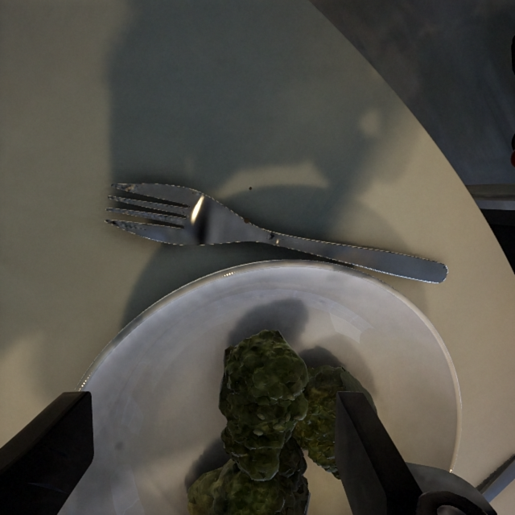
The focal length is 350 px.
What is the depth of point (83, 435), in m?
0.092
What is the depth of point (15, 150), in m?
0.154
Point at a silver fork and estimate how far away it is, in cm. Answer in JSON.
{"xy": [203, 219], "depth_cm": 17.4}
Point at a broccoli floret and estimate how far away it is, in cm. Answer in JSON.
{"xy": [251, 367], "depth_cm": 14.8}
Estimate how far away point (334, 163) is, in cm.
18.6
